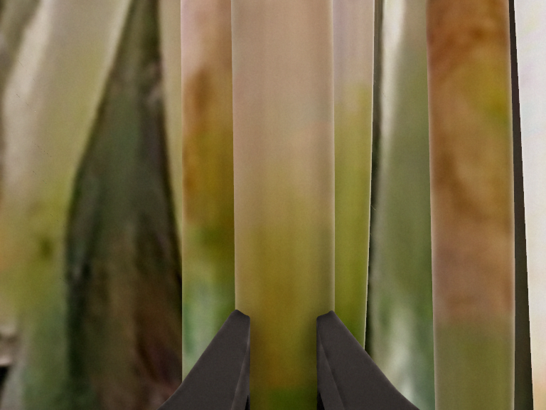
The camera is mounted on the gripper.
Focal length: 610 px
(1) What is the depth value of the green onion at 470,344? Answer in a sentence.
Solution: The green onion at 470,344 appears at a camera distance of 12.7 centimetres.
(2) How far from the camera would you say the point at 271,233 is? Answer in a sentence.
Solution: The distance between the lens and the point at 271,233 is 10.1 centimetres.
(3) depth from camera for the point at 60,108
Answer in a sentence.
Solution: Measured from the camera, the point at 60,108 is 16.8 centimetres away.
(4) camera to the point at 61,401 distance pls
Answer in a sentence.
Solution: Judging by eye, the point at 61,401 is 18.0 centimetres from the camera.
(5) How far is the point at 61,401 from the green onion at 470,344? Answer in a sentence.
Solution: The distance separating the point at 61,401 and the green onion at 470,344 is roughly 12.0 centimetres.
